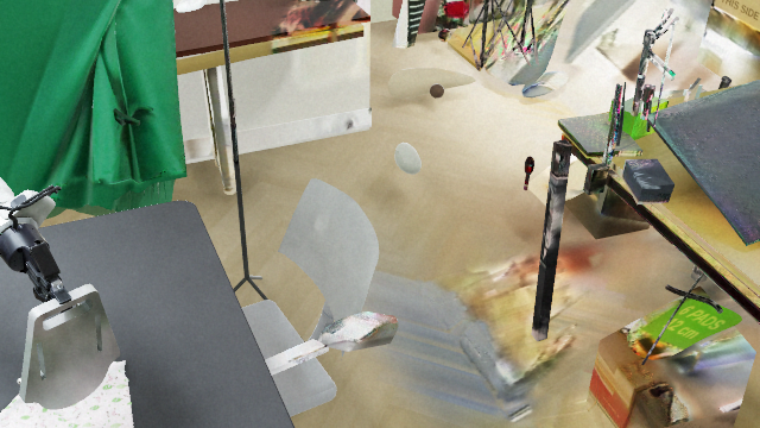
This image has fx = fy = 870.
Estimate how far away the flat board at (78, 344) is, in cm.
146.8
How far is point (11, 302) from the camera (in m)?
2.012
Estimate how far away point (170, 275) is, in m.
2.106
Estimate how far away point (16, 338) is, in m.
1.913
